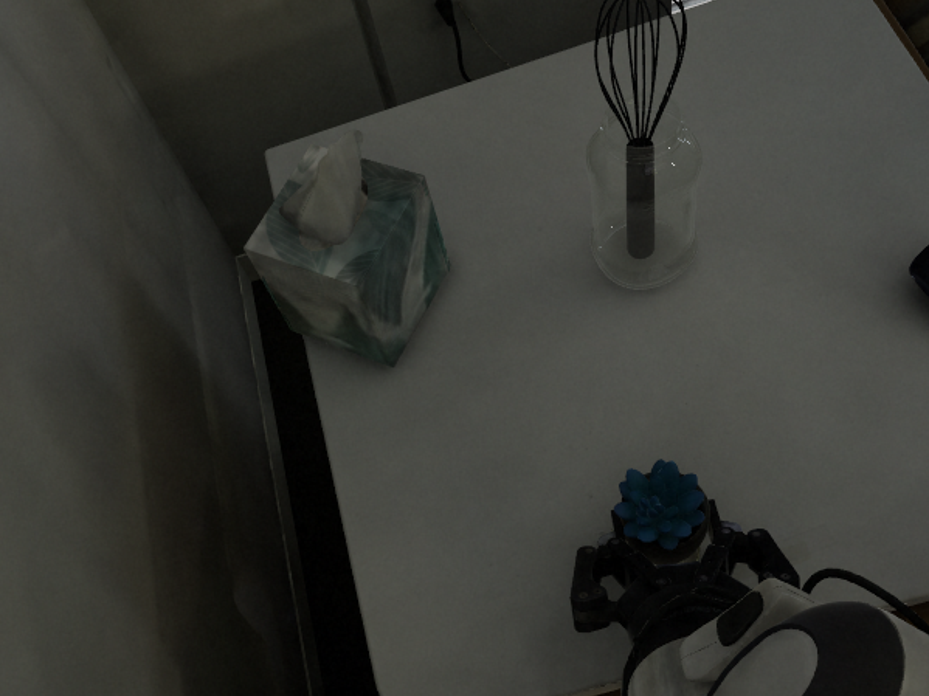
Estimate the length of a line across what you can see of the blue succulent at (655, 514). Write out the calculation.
True size ≈ 5.8 cm
Edge pixels: (623, 528), (705, 494)
Size in the image = √((705 − 623)² + (528 − 494)²) = 89 px
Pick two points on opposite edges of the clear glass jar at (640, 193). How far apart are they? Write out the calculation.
True size ≈ 8.0 cm
Edge pixels: (591, 197), (696, 190)
Size in the image = √((696 − 591)² + (197 − 190)²) = 105 px
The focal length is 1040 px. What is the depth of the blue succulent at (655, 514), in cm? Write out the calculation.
Depth = focal length × true size ÷ size in the image = 1040 × 5.8 ÷ 89 = 67.8 cm
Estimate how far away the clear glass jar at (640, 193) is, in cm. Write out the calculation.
Depth = focal length × true size ÷ size in the image = 1040 × 8.0 ÷ 105 = 79.2 cm
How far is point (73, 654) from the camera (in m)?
0.768
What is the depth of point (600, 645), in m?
0.763
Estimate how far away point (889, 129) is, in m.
0.907
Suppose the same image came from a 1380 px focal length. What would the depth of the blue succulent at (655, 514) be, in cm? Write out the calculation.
Depth = focal length × true size ÷ size in the image = 1380 × 5.8 ÷ 89 = 89.9 cm
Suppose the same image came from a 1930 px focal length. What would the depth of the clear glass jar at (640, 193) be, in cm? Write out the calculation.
Depth = focal length × true size ÷ size in the image = 1930 × 8.0 ÷ 105 = 147.0 cm
